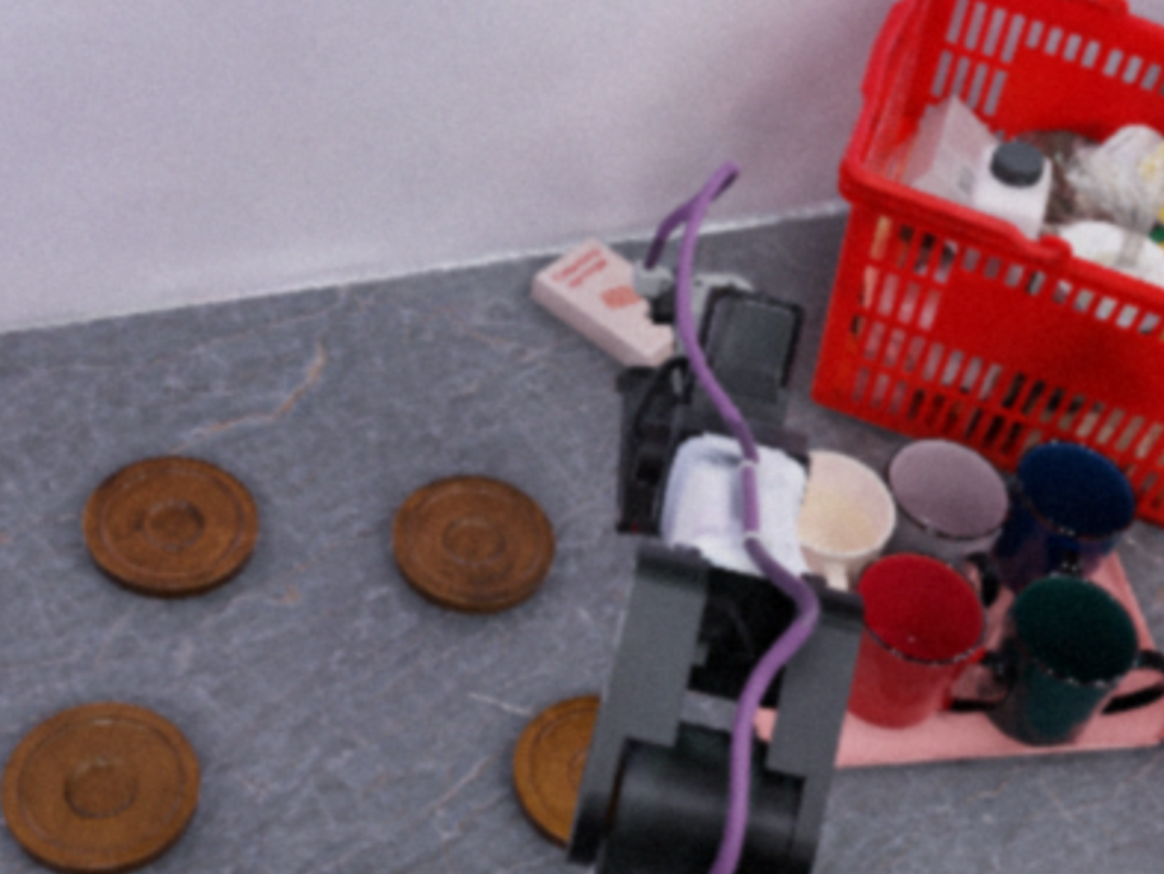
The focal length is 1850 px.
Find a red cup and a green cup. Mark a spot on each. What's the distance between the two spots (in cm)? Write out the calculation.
Red cup: pixel (911, 674), depth ≈ 116.8 cm
Green cup: pixel (1091, 627), depth ≈ 125.0 cm
Offset in the image plane ≈ 13.2 cm
Depth offset = 125.0 − 116.8 = 8.2 cm
Distance = √(offset in the image plane² + depth offset²) = √(13.2² + 8.2²) = 15.5 cm
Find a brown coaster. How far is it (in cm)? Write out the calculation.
Position in the image: (143, 506)
Opposite edges: (83, 527), (259, 527)
Apparent size = 259 − 83 = 176 px
Actual size ≈ 10.9 cm
Distance from the camera = focal length × actual size / apparent size = 1850 × 10.9 / 176 = 114.6 cm
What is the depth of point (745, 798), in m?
0.673
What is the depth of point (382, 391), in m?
1.322
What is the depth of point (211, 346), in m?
1.314
